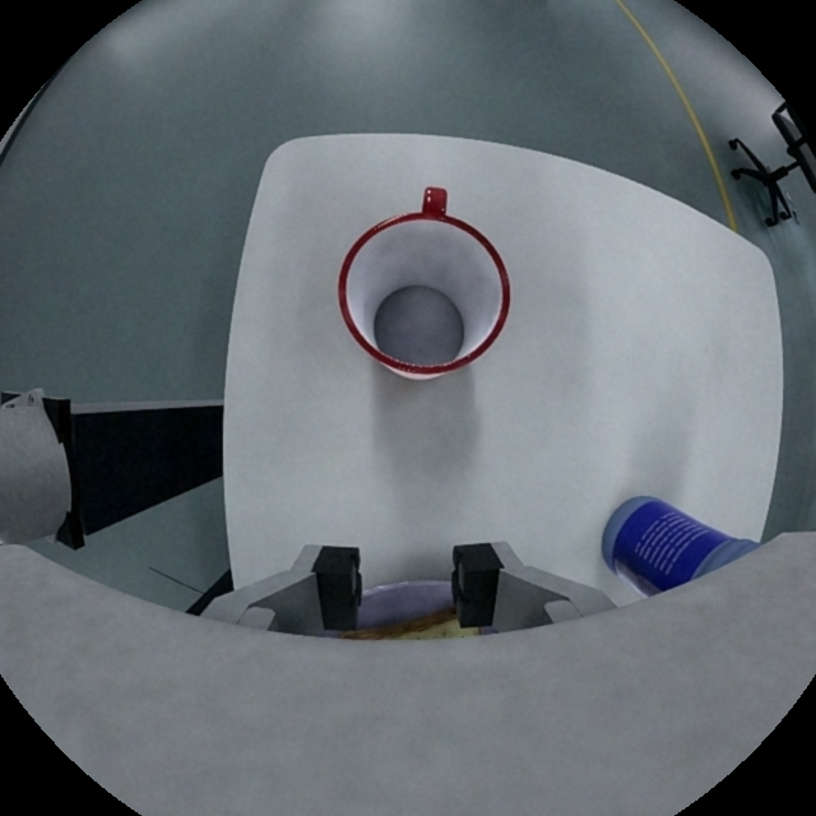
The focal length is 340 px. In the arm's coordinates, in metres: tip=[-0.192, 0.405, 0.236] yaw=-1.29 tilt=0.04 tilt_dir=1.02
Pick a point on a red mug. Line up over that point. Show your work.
Red mug: pixel (399, 301)
Going straight down, the gripper lands at: (407, 465)
Offset right in the picture ≈ -0.004 m
Offset up in the picture ≈ 0.113 m
Picture right, in the arm's axes = (cos(yaw), sin(yaw)) = (cos(-1.29), sin(-1.29)) = (0.277, -0.961)
Picture up, in the arm's axes = (-sin(yaw), cos(yaw)) = (0.961, 0.277)
Move = offset right · picture right + offset up · picture up = -0.004 · (0.277, -0.961) + 0.113 · (0.961, 0.277) = (0.107, 0.035) m
Target = tip + move = (-0.192, 0.405) + (0.107, 0.035) = (-0.085, 0.440) m
Distance to move = √(0.107² + 0.035²) = 0.113 m
Lined up to begin with (within 0.02 m)? 0.113 ≥ 0.02, so no
